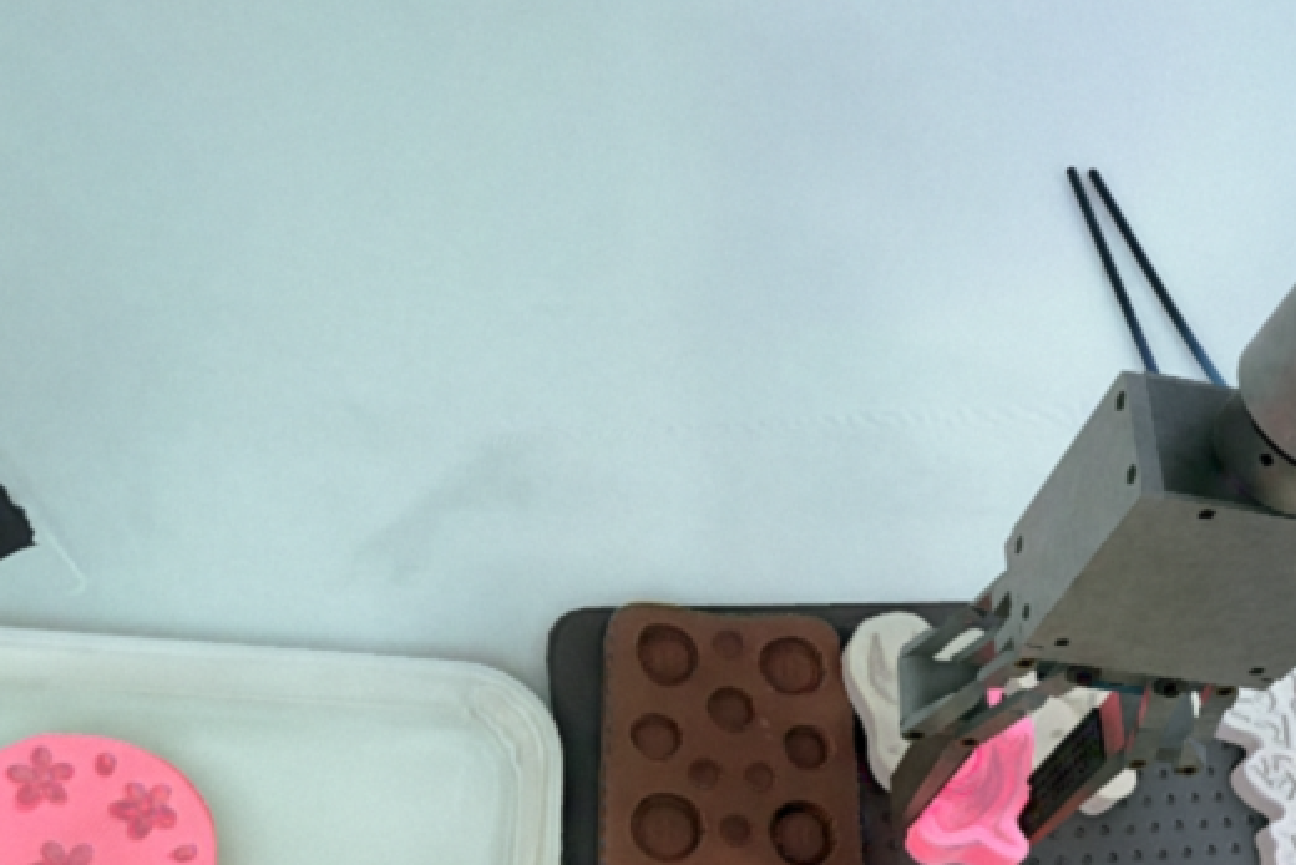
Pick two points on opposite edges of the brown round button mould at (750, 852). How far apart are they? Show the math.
Actual span ≈ 11.1 cm
Endpoints: (598, 852), (862, 852)
Span in the image = 862 - 598 = 264 px
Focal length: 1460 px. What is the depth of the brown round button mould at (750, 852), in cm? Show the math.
Distance = focal length × actual span / span in the image = 1460 × 11.1 / 264 = 61.4 cm
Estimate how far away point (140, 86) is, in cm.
74.1
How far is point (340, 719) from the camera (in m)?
0.591
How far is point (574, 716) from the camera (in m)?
0.620
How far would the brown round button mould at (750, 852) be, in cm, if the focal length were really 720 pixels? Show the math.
Distance = focal length × actual span / span in the image = 720 × 11.1 / 264 = 30.3 cm
